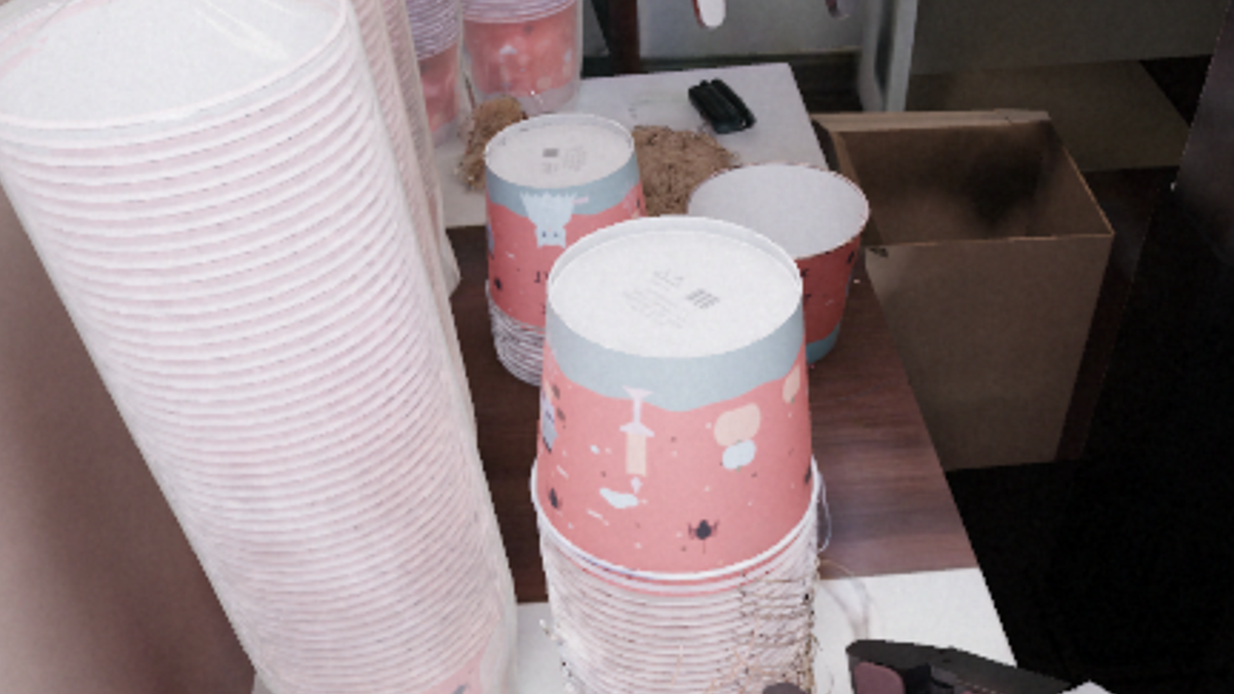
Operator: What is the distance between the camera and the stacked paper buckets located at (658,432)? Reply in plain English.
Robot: As far as I can tell, the stacked paper buckets located at (658,432) are 59.5 cm from the camera.
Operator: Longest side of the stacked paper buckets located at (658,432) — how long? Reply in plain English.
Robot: In real life, the stacked paper buckets located at (658,432) are about 20.0 cm long.
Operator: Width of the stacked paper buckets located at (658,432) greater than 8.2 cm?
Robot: yes
